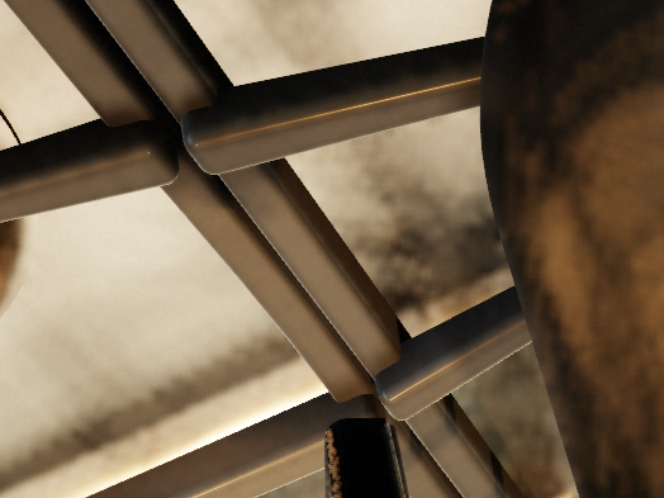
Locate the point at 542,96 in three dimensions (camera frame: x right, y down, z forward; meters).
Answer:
(0.025, -0.018, 0.187)

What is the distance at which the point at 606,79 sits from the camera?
17.1 centimetres

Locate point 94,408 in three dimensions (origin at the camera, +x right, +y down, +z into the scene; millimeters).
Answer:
(-59, 39, 382)

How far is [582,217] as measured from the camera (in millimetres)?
174

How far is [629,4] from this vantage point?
0.558 ft

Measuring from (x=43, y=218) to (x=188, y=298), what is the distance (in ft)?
0.14

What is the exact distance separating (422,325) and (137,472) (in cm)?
8.4

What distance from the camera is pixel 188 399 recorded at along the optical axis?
0.39 meters

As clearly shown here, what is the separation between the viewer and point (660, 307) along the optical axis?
0.15 meters

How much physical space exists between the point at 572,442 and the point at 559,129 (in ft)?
0.12

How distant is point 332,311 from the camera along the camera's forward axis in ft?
0.89

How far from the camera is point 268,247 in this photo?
0.854 feet

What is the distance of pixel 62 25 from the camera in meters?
0.22

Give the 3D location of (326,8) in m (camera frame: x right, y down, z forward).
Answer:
(-0.001, -0.048, 0.312)

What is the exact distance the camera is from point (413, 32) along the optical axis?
0.32 m

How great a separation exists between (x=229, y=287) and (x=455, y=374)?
96 millimetres
